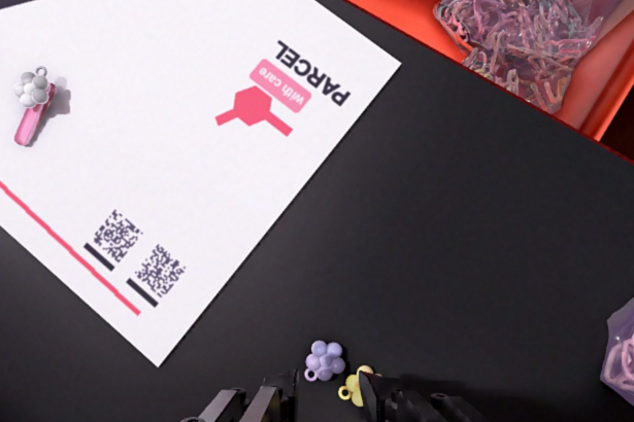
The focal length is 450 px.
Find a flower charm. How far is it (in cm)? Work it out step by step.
Location: (329, 355)
Edge pixels: (306, 360), (343, 360)
Apparent span = 343 − 306 = 37 px
True span ≈ 2.1 cm
Distance from the camera = focal length × true span / apparent span = 450 × 2.1 / 37 = 25.5 cm
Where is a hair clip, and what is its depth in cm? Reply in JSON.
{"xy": [28, 131], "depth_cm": 28.9}
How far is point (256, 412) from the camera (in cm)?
12.9
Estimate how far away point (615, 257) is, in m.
0.265
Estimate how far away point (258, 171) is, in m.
0.282
